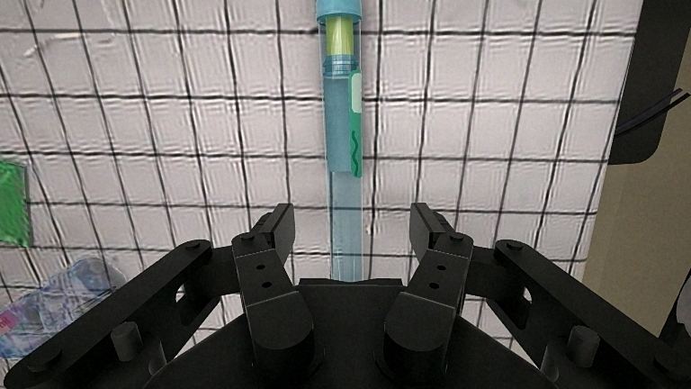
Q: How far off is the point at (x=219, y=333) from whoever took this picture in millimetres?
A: 67 mm
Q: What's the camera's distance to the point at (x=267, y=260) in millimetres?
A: 85 mm
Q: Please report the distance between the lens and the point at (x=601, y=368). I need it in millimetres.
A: 63 mm
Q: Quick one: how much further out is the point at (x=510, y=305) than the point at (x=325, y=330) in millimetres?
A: 33 mm
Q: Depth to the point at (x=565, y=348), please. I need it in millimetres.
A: 69 mm
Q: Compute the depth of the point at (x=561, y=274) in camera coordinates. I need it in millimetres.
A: 85 mm
